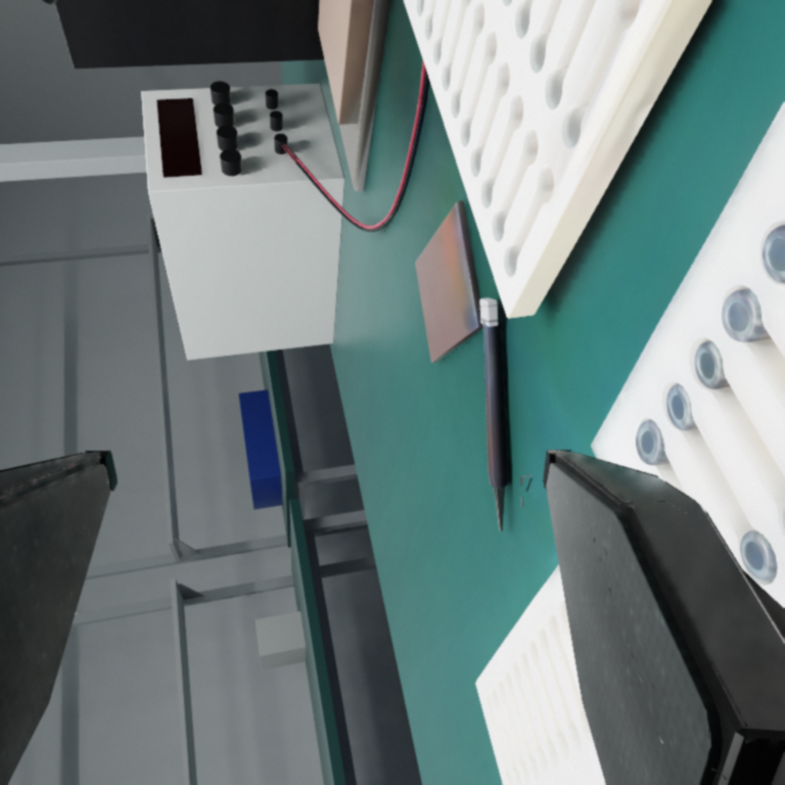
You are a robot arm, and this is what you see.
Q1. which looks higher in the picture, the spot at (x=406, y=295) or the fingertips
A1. the spot at (x=406, y=295)

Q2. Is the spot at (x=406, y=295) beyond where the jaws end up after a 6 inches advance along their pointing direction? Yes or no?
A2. yes

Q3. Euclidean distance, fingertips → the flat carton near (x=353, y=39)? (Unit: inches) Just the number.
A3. 16.1

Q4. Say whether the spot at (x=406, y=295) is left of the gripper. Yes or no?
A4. no

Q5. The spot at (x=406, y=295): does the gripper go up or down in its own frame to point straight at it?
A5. down

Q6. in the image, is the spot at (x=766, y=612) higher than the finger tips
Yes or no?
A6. no

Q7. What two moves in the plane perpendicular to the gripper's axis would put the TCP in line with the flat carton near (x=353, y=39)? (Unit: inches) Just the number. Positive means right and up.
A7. -0.6, 1.4

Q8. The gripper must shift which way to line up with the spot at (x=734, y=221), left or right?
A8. right

